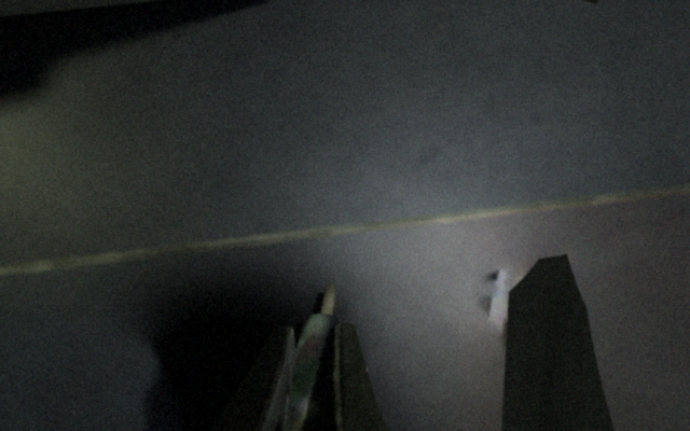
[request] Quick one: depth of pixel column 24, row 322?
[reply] It's 14.2cm away.
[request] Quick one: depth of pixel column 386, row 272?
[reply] It's 14.6cm away.
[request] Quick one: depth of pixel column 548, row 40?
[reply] It's 16.9cm away.
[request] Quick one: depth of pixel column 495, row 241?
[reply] It's 14.9cm away.
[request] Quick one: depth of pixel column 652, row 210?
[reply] It's 15.2cm away.
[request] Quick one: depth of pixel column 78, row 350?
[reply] It's 14.0cm away.
